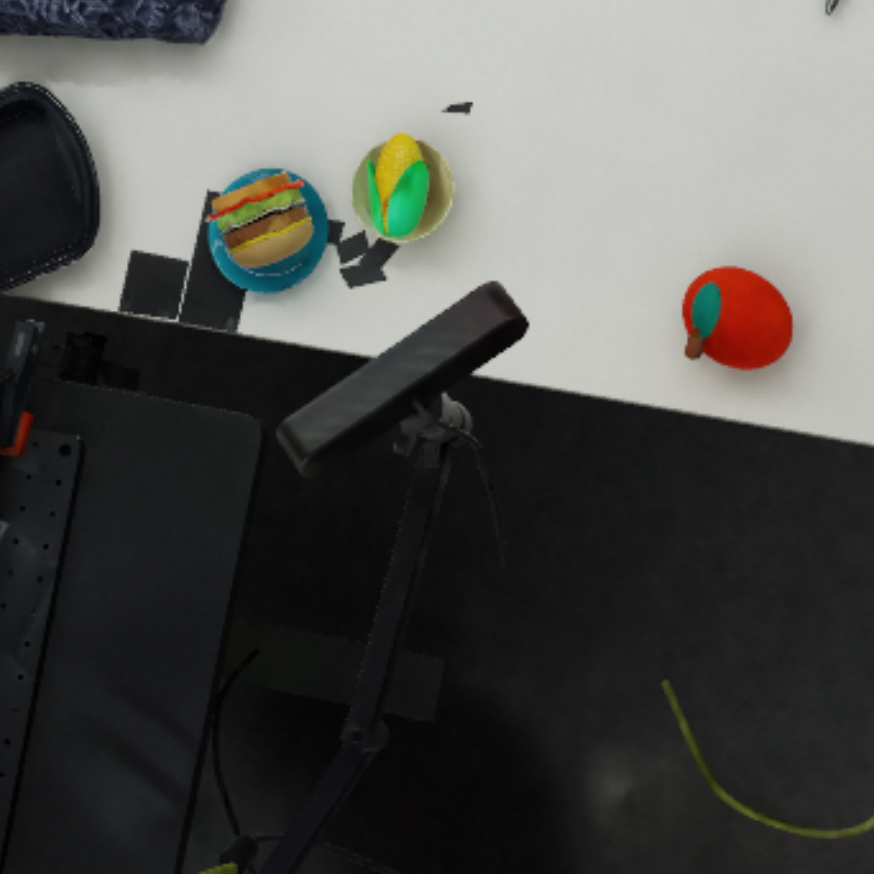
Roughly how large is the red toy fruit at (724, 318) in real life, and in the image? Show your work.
Actual size ≈ 8.1 cm
Opposite edges: (682, 318), (791, 318)
Apparent size = 791 − 682 = 109 px
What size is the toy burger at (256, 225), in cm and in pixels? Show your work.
Actual size ≈ 6.8 cm
Opposite edges: (222, 238), (306, 207)
Apparent size = √((306 − 222)² + (238 − 207)²) = 90 px
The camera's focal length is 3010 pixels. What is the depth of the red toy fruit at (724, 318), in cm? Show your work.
Distance = focal length × actual size / apparent size = 3010 × 8.1 / 109 = 223.7 cm
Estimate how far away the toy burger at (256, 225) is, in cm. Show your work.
Distance = focal length × actual size / apparent size = 3010 × 6.8 / 90 = 227.4 cm
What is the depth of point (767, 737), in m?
3.001
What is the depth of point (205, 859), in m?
3.113
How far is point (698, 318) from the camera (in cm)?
222.6
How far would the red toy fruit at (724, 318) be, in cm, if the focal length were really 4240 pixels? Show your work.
Distance = focal length × actual size / apparent size = 4240 × 8.1 / 109 = 315.1 cm
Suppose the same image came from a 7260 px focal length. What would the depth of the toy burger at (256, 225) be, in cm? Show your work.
Distance = focal length × actual size / apparent size = 7260 × 6.8 / 90 = 548.5 cm
